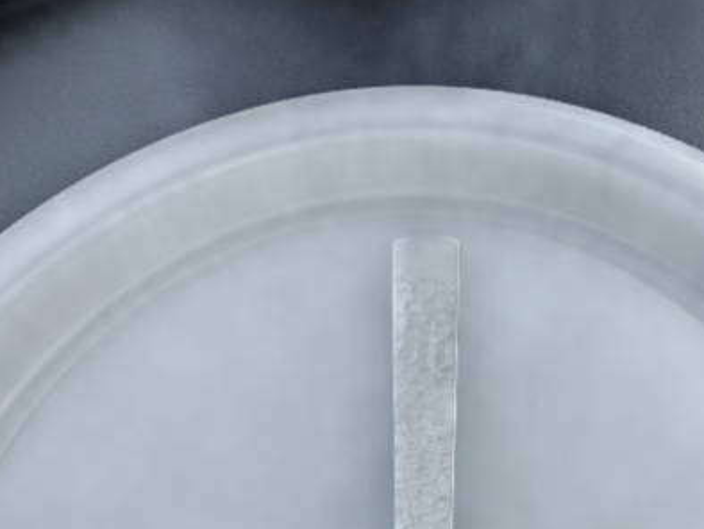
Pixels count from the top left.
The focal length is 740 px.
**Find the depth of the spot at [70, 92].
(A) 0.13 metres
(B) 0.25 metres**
B

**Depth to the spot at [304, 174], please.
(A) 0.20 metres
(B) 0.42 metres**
A

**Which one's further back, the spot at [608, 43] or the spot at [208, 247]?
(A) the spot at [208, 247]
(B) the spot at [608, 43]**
B

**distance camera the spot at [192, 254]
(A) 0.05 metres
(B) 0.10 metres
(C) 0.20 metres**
C

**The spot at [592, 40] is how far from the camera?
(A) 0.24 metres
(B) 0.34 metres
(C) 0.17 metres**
A

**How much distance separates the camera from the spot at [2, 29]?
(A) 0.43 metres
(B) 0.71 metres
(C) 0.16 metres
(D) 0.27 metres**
D

